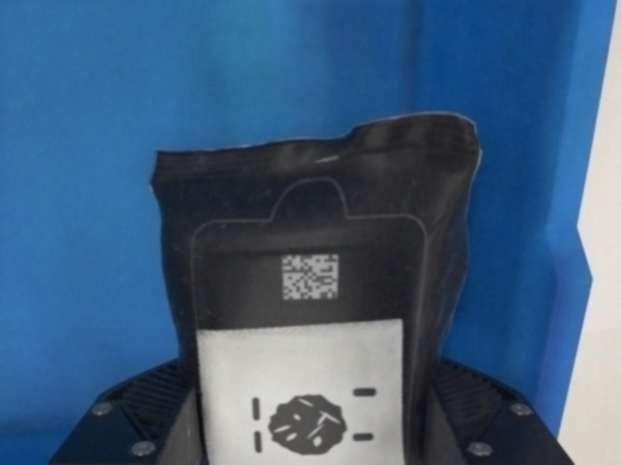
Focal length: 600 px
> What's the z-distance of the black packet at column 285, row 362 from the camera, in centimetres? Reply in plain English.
16.1 centimeters or so.
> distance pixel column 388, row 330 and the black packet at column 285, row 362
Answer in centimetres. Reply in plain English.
That's roughly 2.9 centimeters.
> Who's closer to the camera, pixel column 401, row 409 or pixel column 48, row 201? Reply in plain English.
That's pixel column 401, row 409.
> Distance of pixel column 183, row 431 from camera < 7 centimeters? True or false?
False
